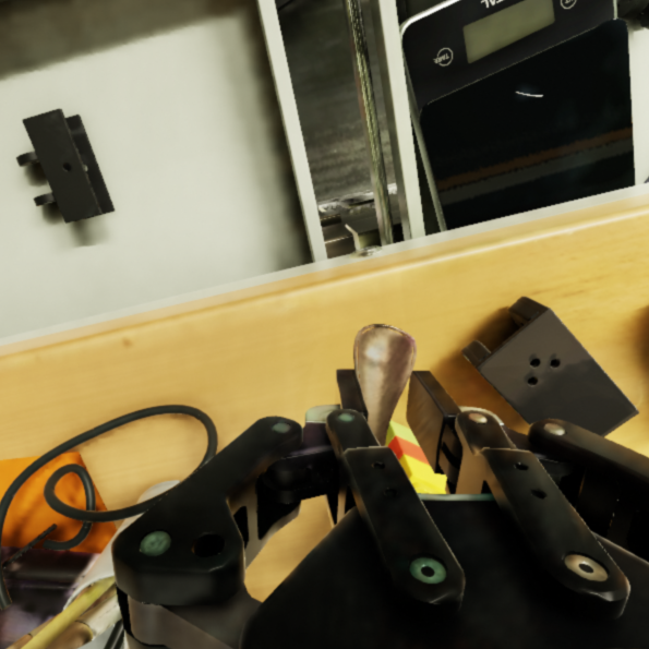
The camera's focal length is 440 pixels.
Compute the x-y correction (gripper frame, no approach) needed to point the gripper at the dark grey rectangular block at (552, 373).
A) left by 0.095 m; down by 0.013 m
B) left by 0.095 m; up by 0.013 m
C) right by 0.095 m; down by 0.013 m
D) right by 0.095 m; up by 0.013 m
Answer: C) right by 0.095 m; down by 0.013 m
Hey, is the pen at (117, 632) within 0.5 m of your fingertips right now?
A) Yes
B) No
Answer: A) Yes
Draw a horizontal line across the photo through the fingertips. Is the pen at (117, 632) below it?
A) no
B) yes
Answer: B) yes
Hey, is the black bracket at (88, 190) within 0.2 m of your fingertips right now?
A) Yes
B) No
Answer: B) No
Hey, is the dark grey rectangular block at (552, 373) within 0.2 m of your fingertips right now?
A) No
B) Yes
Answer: B) Yes
